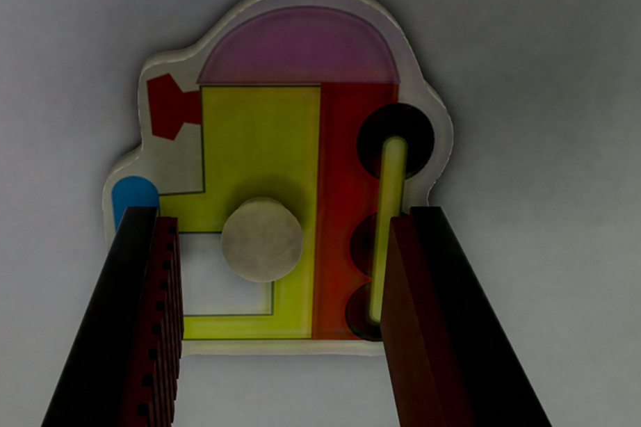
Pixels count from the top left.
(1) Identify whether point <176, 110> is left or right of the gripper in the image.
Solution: That's left.
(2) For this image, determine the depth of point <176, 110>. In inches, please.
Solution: Close to 4.7 inches.
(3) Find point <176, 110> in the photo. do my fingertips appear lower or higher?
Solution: The fingertips are lower in the photo.
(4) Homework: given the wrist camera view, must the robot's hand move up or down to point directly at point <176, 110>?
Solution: Up, in the image.
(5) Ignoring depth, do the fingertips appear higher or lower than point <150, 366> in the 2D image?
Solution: In the 2D image, the fingertips appear higher than point <150, 366>.
